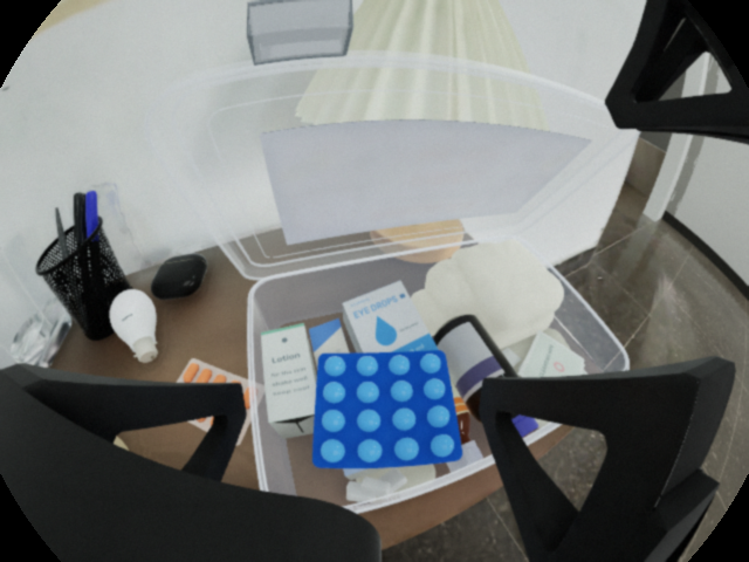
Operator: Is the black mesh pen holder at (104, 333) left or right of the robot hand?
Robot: Left.
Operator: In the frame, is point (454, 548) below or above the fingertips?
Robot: Below.
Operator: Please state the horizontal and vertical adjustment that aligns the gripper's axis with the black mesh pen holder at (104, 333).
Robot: 10.1 in left / 0.6 in down.
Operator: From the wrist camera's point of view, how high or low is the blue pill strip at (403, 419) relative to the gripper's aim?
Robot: 1.2 in down.
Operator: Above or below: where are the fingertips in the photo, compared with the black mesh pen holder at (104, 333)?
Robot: Below.
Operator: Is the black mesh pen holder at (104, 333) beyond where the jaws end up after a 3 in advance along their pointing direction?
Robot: Yep.
